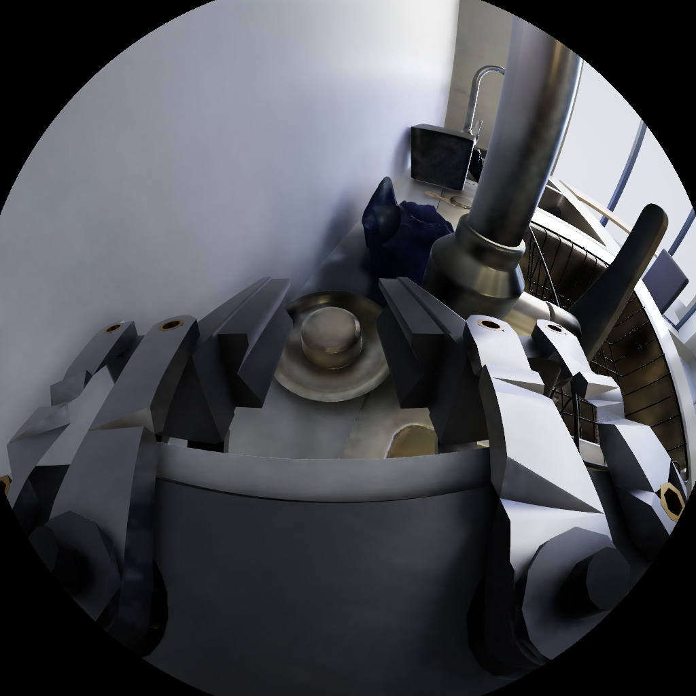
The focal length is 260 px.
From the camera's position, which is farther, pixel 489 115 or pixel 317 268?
pixel 489 115

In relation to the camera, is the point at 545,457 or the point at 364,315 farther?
the point at 364,315

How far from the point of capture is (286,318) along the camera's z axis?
0.10 m

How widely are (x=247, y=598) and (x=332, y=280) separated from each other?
0.651ft

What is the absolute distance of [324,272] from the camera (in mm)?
202

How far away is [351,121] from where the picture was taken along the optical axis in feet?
0.48

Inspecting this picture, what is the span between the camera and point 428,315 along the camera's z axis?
64mm

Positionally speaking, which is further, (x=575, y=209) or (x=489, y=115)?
(x=489, y=115)

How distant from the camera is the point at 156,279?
7.2cm

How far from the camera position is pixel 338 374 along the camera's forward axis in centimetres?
14.3

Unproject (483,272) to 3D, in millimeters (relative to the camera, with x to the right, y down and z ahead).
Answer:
(49, -27, 81)

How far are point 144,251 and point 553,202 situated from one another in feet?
3.32

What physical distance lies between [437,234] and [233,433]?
0.15m

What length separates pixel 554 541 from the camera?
0.032 ft

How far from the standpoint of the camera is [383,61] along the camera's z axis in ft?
0.44

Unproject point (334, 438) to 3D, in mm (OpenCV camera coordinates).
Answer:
(-7, 47, 127)

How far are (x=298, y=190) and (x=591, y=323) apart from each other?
17.3 cm
